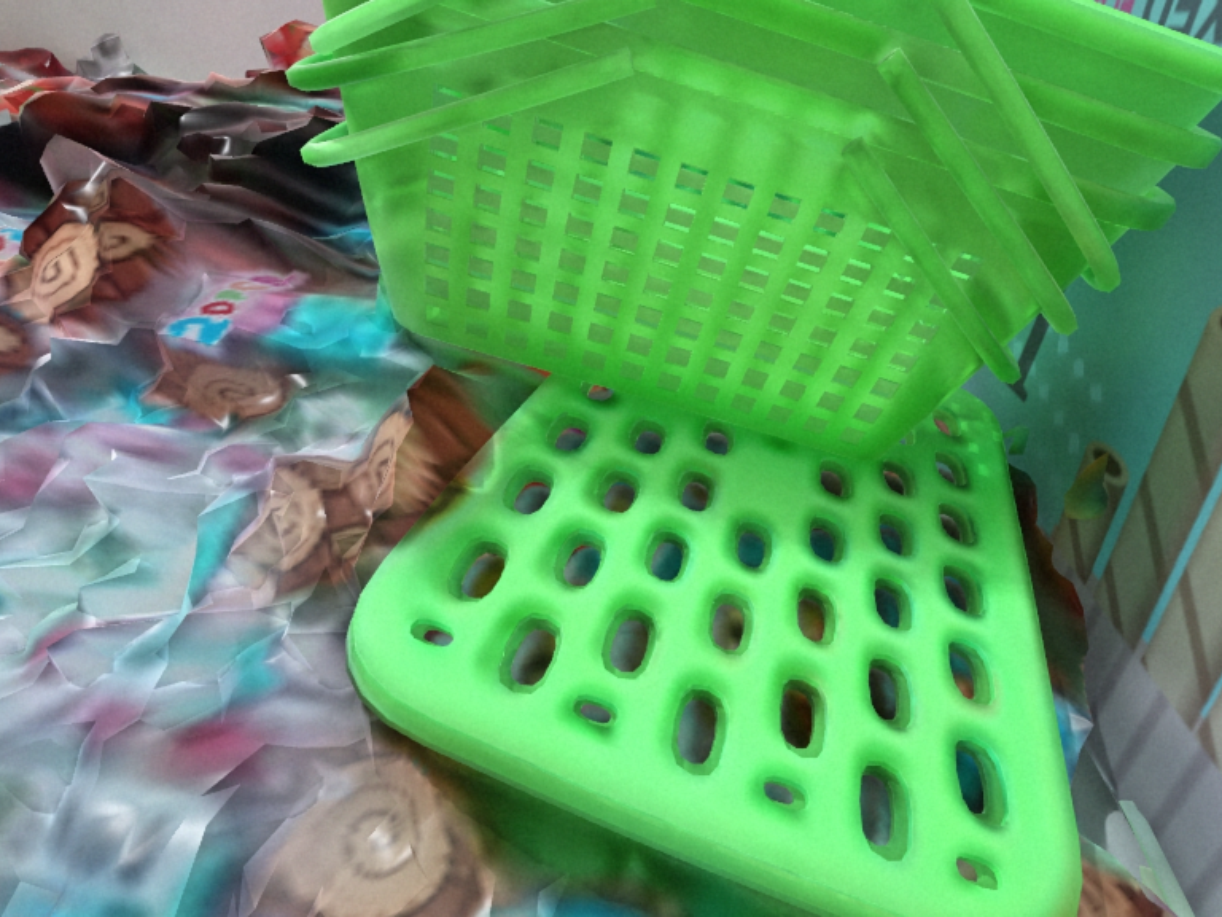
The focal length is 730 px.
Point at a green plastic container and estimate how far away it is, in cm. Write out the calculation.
Location: (1014, 723)
Opposite edges: (348, 632), (1045, 657)
Size in the image = √((1045 − 348)² + (657 − 632)²) = 697 px
Actual size ≈ 15.3 cm
Depth = focal length × actual size ÷ size in the image = 730 × 15.3 ÷ 697 = 16.0 cm
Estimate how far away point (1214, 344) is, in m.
0.169
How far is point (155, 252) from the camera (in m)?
0.209
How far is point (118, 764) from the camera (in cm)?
12.7
